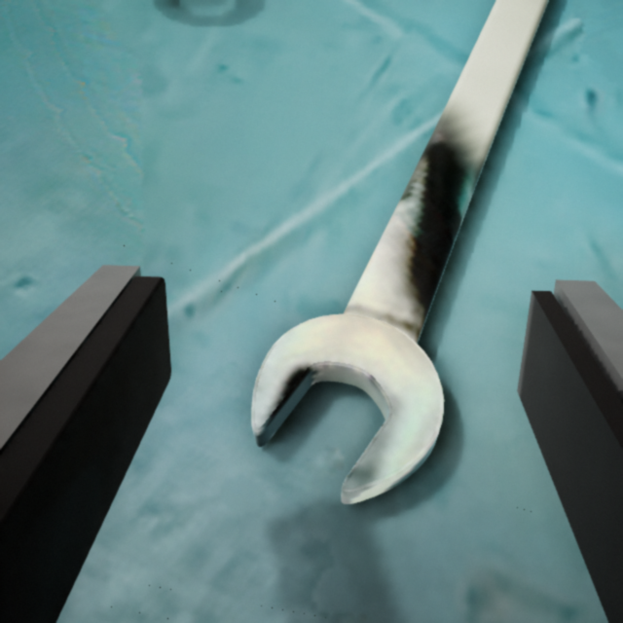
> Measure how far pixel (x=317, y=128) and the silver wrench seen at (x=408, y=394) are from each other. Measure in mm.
61 mm
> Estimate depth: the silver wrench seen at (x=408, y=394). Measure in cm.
10.6 cm
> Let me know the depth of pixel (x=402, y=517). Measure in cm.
10.4 cm
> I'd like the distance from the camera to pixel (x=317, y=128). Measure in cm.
14.4 cm
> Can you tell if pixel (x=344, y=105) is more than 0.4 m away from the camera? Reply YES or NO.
NO
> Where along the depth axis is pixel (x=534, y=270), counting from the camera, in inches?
4.9 in
